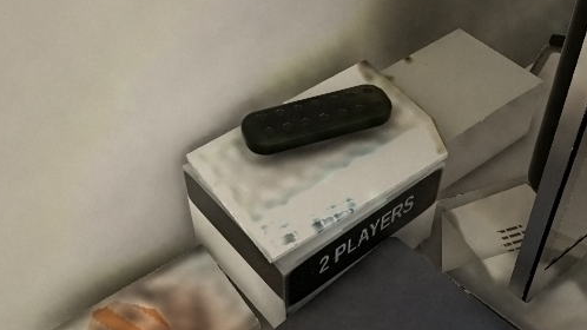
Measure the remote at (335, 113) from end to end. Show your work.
True size ≈ 11.4 cm
Opposite edges: (242, 137), (391, 100)
Size in the image = √((391 - 242)² + (137 - 100)²) = 154 px
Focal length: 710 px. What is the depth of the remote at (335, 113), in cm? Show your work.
Distance from the camera = focal length × true size / size in the image = 710 × 11.4 / 154 = 52.6 cm
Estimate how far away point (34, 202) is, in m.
0.459
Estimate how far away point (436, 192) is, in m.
0.537
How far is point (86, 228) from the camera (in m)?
0.506
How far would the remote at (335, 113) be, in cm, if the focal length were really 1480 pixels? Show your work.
Distance from the camera = focal length × true size / size in the image = 1480 × 11.4 / 154 = 109.6 cm
